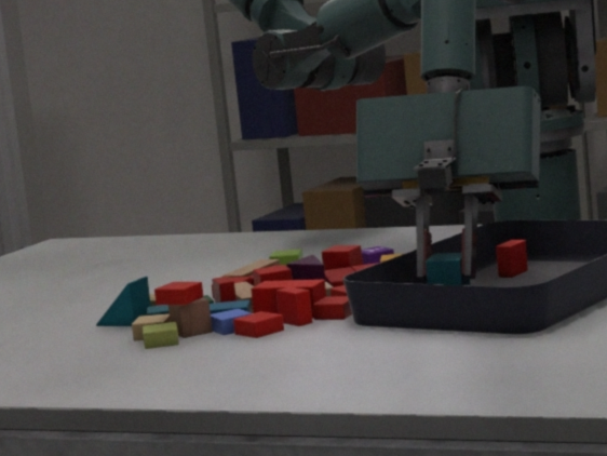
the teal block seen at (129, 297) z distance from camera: 1.4 metres
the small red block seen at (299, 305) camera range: 1.4 metres
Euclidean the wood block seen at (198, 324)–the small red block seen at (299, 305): 0.1 metres
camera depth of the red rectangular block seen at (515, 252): 1.5 metres
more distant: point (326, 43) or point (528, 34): point (528, 34)
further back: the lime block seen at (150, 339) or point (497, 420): the lime block seen at (150, 339)
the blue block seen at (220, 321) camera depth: 1.4 metres
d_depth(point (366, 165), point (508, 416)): 0.3 metres
